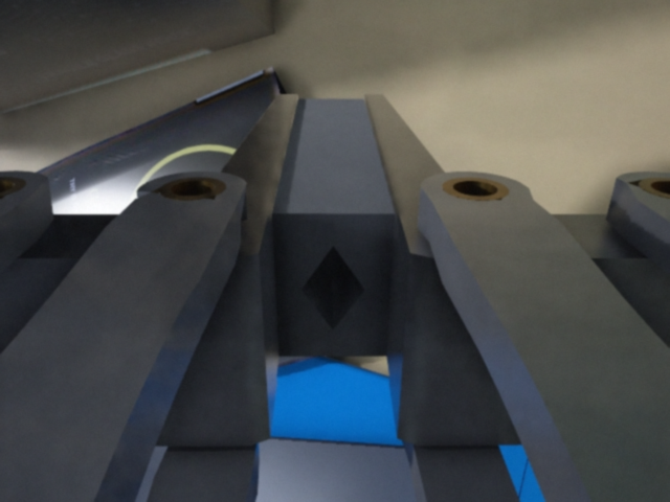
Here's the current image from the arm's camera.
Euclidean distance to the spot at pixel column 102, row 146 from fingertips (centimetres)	10.8
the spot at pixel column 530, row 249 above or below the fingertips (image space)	below
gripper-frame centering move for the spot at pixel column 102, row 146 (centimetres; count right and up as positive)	(-7.7, -2.1)
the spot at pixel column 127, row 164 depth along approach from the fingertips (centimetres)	6.2
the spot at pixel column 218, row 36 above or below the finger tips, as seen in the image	above
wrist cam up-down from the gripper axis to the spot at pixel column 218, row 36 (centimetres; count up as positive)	1.5
